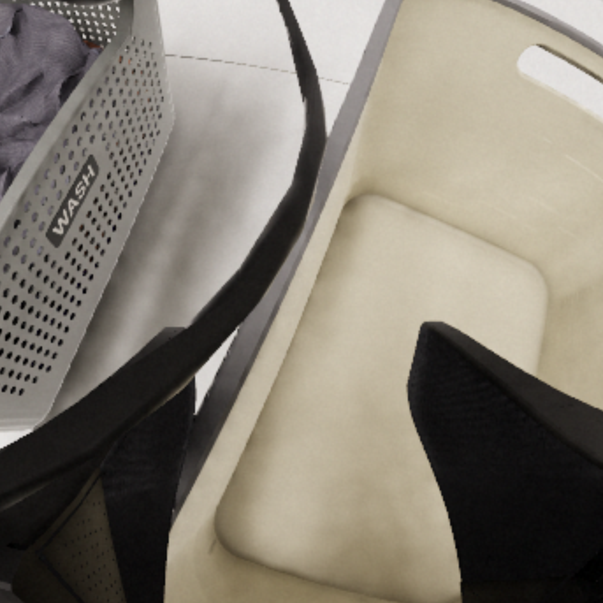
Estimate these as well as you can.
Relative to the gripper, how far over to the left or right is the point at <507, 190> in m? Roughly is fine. right by 0.17 meters
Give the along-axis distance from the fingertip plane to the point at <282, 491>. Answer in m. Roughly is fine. approx. 0.10 meters
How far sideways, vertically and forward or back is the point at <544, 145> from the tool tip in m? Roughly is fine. right by 0.18 meters, up by 0.04 meters and forward by 0.16 meters
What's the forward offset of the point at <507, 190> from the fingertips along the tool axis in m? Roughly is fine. approx. 0.20 meters
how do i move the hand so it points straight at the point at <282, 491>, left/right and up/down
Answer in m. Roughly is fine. left by 0.00 meters and down by 0.19 meters
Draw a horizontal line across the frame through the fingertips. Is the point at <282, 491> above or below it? below
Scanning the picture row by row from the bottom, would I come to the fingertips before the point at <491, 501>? no
